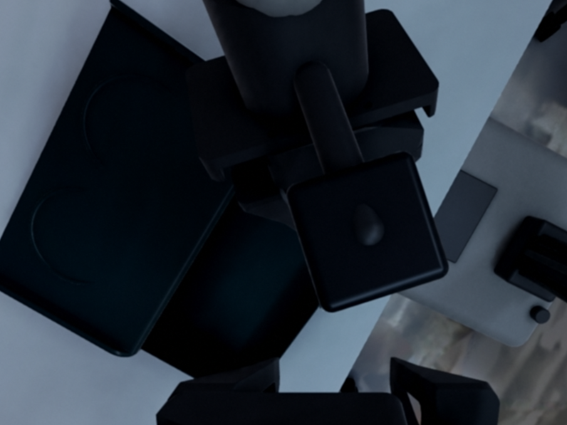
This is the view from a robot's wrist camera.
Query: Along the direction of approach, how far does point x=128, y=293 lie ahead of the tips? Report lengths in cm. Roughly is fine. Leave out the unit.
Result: 14
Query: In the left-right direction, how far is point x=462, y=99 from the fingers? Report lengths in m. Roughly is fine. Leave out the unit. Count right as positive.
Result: 0.12
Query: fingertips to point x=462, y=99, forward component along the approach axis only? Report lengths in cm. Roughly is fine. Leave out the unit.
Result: 21
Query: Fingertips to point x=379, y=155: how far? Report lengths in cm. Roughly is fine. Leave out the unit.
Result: 11
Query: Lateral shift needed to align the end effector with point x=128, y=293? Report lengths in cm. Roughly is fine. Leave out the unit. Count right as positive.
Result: -17
